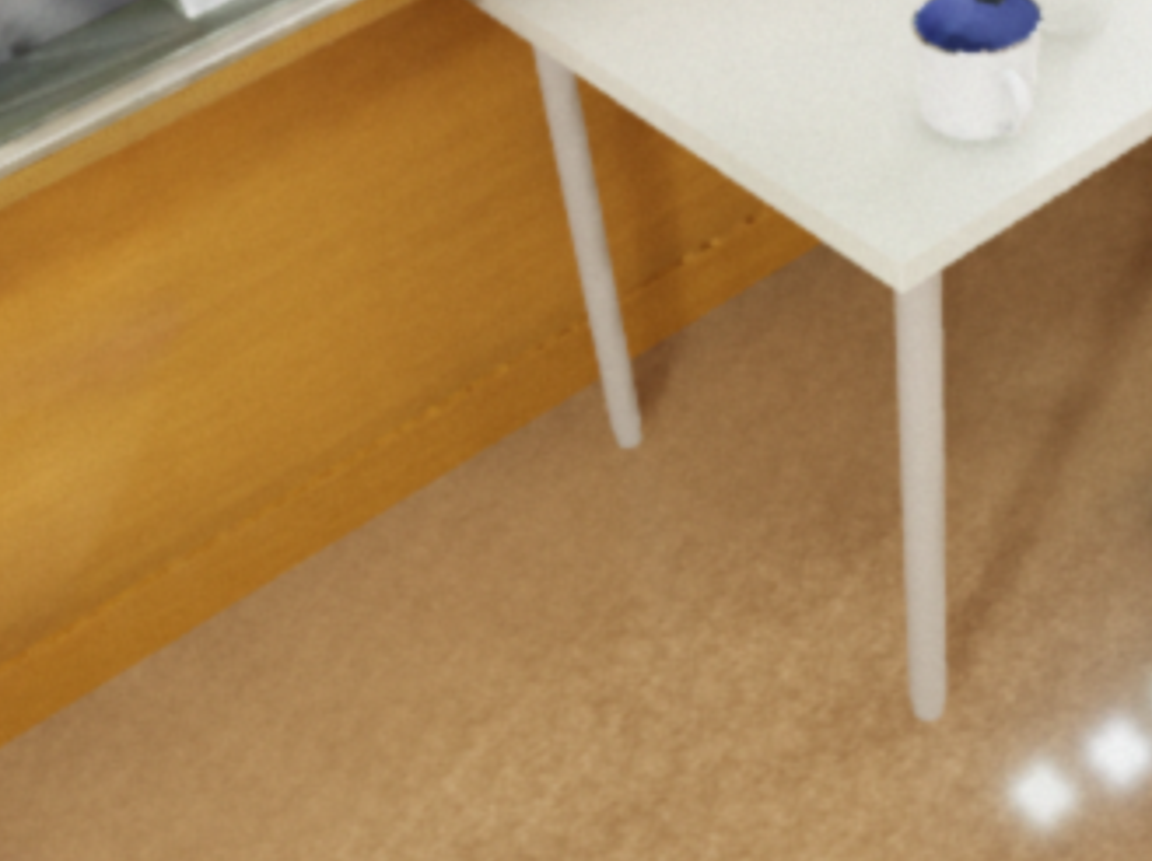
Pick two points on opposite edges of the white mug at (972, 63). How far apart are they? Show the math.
Physical size ≈ 8.9 cm
Edge pixels: (918, 63), (1036, 63)
Apparent size = 1036 − 918 = 118 px
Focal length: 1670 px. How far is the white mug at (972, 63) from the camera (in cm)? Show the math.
Depth = focal length × physical size / apparent size = 1670 × 8.9 / 118 = 126.0 cm
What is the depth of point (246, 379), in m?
1.988
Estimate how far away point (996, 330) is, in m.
2.253
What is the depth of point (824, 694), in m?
1.890
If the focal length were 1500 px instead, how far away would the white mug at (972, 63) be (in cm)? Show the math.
Depth = focal length × physical size / apparent size = 1500 × 8.9 / 118 = 113.1 cm
